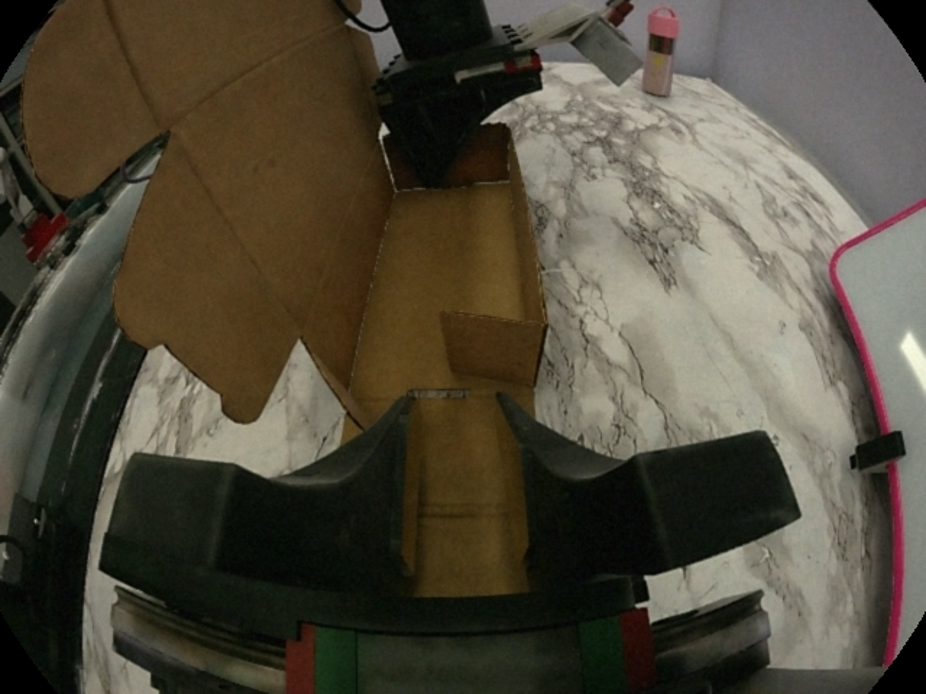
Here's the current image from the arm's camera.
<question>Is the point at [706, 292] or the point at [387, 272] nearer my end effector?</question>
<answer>the point at [387, 272]</answer>
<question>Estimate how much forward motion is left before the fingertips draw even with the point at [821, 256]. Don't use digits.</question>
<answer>ninety-four millimetres</answer>
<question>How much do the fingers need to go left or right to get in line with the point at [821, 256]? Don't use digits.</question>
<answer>right three hundred five millimetres</answer>
